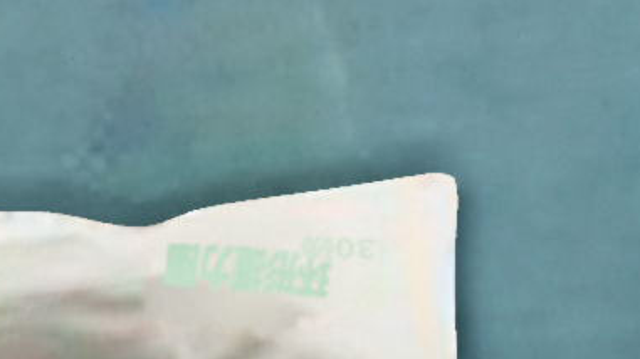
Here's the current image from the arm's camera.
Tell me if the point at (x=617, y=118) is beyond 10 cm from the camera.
yes

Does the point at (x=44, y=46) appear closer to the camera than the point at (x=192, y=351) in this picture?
no

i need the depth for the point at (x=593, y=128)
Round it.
about 20 cm

